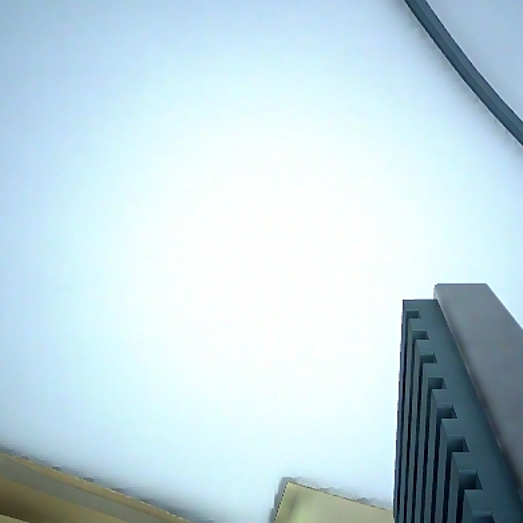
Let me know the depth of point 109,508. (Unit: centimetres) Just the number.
19.6
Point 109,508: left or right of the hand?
left
